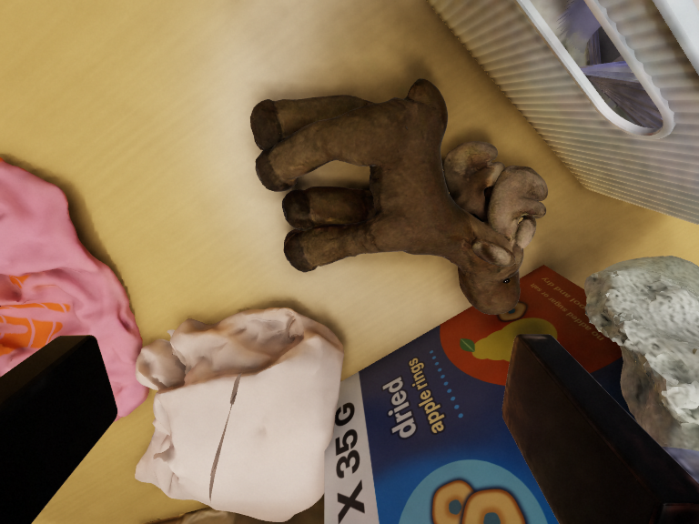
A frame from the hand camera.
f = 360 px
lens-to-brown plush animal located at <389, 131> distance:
21 cm
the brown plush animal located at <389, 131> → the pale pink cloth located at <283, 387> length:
20 cm
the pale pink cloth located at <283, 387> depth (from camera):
27 cm
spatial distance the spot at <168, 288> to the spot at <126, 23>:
19 cm
